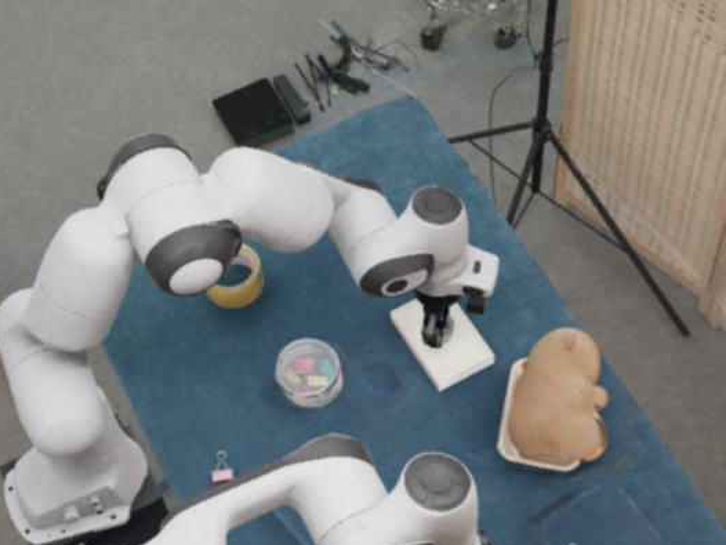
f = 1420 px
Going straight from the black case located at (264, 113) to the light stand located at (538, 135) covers 0.78 m.
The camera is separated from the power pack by 3.52 m.
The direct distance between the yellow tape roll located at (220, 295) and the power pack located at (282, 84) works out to 1.32 m.
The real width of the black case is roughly 0.16 m.
